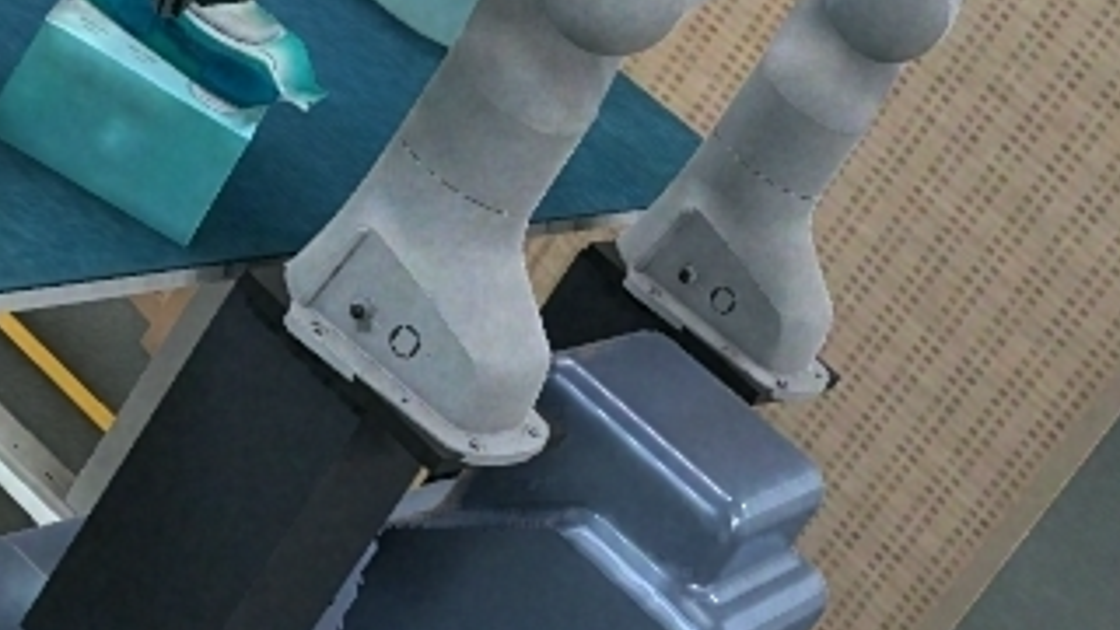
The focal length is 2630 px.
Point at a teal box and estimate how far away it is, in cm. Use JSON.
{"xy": [183, 141], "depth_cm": 180.6}
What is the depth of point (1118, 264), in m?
2.882
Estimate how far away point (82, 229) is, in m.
1.770
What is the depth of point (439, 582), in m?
1.999
